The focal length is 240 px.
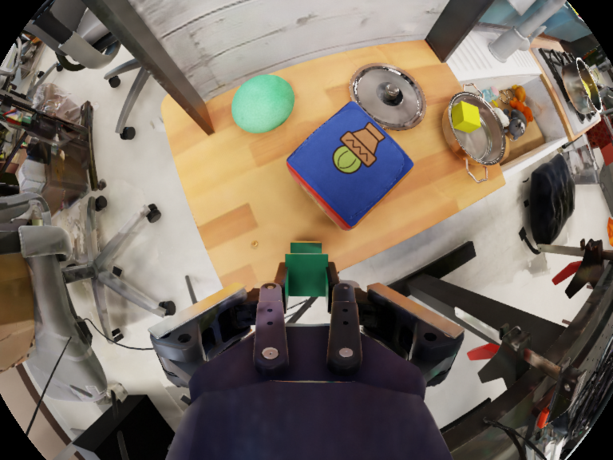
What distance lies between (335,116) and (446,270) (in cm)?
85.2

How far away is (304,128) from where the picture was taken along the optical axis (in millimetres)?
250

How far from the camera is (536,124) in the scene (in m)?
0.343

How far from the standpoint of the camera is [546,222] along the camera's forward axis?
25.84 inches

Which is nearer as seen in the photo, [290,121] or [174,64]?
[174,64]

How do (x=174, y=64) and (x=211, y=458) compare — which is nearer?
(x=211, y=458)

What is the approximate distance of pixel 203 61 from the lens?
0.181 meters

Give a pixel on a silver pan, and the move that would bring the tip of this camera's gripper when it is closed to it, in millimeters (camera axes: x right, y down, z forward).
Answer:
(488, 145), offset (252, -151, 77)

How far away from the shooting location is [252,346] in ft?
0.269

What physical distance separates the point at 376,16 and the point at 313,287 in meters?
0.296

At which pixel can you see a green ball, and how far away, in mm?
(264,101), 194 mm

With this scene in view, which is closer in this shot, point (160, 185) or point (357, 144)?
point (357, 144)

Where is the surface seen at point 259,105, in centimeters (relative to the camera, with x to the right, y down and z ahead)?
(-4.2, -11.3, 19.5)

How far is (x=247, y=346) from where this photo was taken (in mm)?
82

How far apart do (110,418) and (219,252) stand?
123.0 centimetres

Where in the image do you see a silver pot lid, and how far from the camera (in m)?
(368, 85), 0.247 m

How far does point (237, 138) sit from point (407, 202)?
0.205 meters

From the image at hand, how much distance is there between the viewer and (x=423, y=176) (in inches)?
9.94

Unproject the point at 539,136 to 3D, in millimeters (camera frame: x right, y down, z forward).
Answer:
(545, -218, 340)

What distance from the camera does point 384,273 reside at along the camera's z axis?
0.832 metres

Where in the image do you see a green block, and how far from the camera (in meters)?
(304, 280), 0.159 meters
